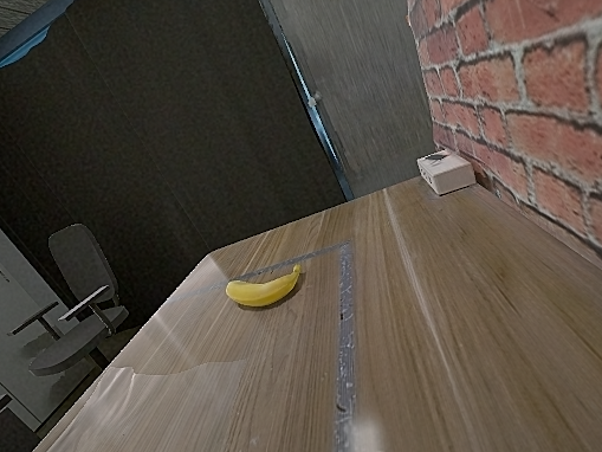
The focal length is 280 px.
* **depth of the spot at pixel (x=581, y=194):** 10 inches
* **depth of the white box at (x=440, y=173):** 20 inches
* **depth of the yellow banana at (x=264, y=296):** 18 inches
* **depth of the spot at pixel (x=437, y=367):** 10 inches
* **depth of the spot at pixel (x=401, y=73):** 61 inches
* **depth of the spot at pixel (x=328, y=96):** 66 inches
* **depth of the spot at pixel (x=576, y=172):** 10 inches
* **farther of the spot at pixel (x=494, y=304) and the spot at pixel (x=183, y=95):** The spot at pixel (x=183, y=95)
